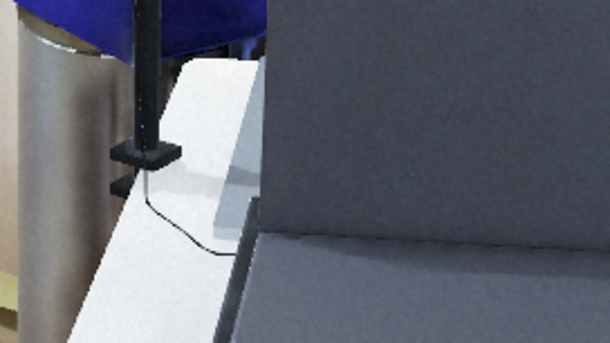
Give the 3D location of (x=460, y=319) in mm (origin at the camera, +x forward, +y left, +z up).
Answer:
(3841, -135, -128)

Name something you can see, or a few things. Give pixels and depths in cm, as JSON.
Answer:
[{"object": "black stand", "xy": [494, 175], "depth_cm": 397.3}]

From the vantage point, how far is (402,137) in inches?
156.51

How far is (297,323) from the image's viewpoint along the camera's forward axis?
3.83 metres

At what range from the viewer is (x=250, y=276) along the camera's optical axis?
3914 mm

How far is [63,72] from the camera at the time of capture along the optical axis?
503.0 cm

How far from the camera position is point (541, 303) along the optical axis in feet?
12.71

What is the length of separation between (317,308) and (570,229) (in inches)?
10.40

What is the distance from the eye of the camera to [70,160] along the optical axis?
16.621ft

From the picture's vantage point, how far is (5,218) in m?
5.71

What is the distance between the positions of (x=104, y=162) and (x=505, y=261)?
1172mm

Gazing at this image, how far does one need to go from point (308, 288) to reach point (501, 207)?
20.4 cm

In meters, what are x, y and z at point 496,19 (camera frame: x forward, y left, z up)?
(3.952, -0.171, 0.136)

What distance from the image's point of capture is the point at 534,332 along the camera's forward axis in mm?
3819
